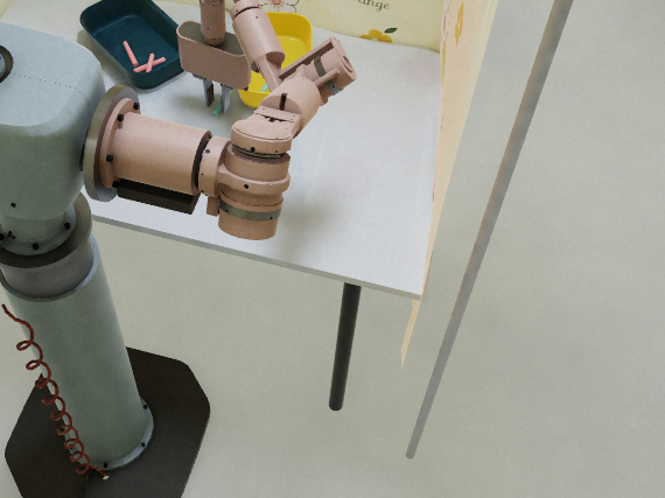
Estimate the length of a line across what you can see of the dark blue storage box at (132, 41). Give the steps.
Physical size ≈ 16.6 cm
Opposite edges: (110, 64), (163, 11)
Apparent size = √((163 - 110)² + (64 - 11)²) = 75 px
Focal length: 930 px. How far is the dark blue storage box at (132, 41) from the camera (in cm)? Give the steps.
Depth = focal length × physical size / apparent size = 930 × 16.6 / 75 = 205.8 cm
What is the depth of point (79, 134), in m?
1.254
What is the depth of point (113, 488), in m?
2.204
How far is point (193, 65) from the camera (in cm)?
184.8
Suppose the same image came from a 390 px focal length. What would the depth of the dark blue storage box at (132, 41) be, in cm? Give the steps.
Depth = focal length × physical size / apparent size = 390 × 16.6 / 75 = 86.3 cm
